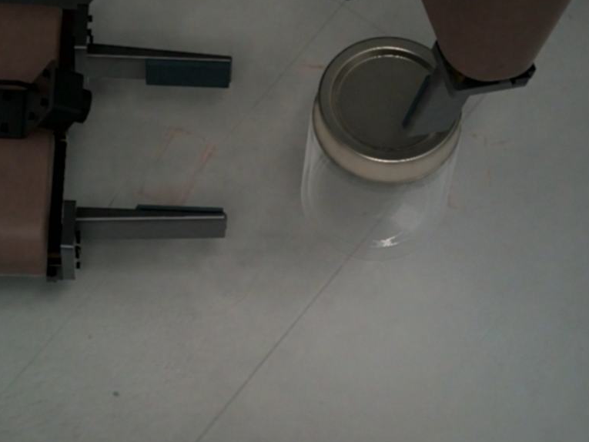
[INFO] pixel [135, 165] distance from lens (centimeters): 140
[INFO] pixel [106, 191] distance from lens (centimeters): 140
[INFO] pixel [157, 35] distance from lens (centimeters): 144
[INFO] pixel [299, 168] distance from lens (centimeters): 141
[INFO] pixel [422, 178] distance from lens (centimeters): 131
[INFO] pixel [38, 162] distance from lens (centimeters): 132
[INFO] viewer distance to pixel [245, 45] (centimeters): 144
